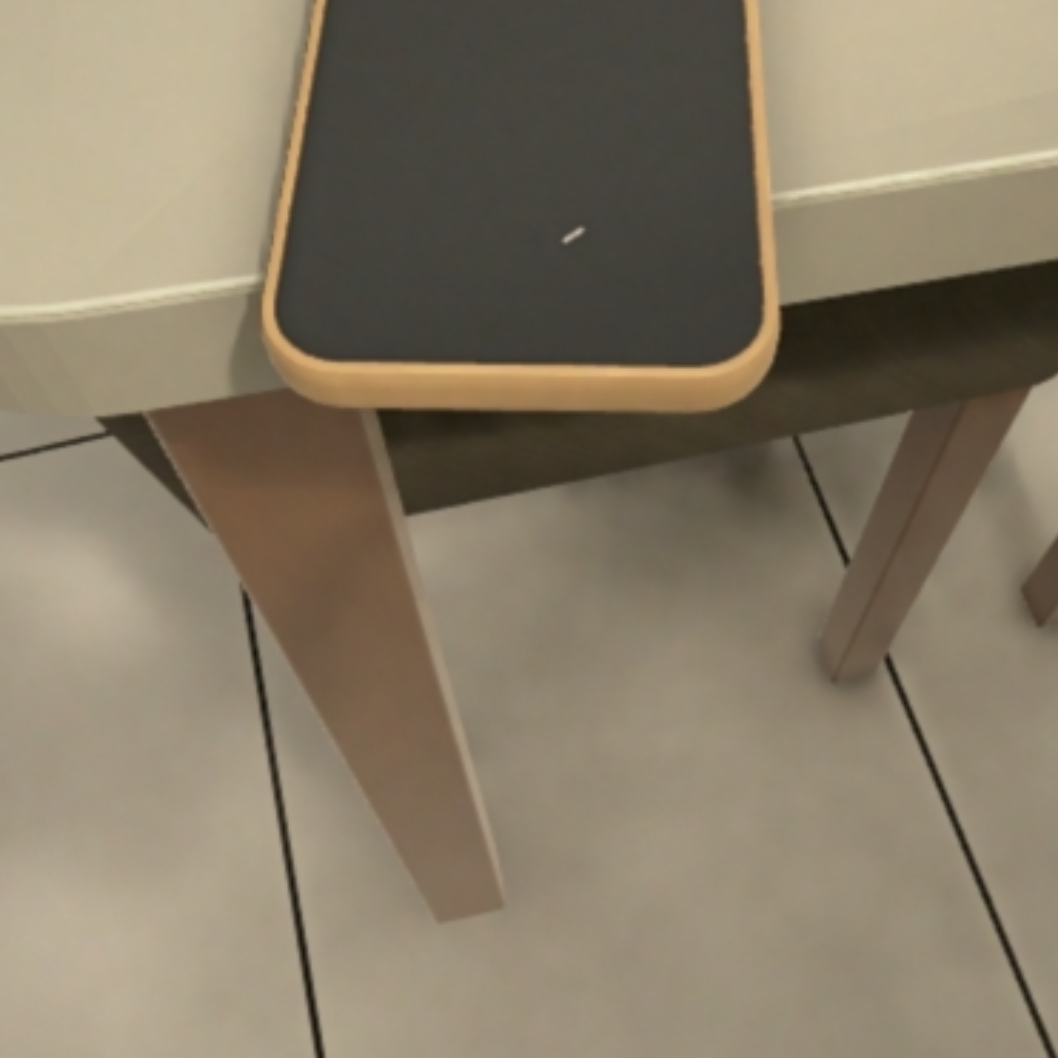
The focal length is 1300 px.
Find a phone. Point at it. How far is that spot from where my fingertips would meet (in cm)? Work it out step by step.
Where the fingertips would meet: at (593, 358), depth ≈ 7.3 cm
Phone: at (591, 64), depth ≈ 21.1 cm
Forward = object depth - fingertip depth = 21.1 - 7.3 = 13.8 cm
Right of the fingertips ≈ -0.4 cm
Down from the fingertips ≈ -5.5 cm
Straight-line distance = √(forward² + right² + down²) = √(13.8² + (-0.4)² + (-5.5)²) = 14.9 cm
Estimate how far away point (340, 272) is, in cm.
18.8
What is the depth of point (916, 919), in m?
0.873
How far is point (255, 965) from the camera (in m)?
0.848
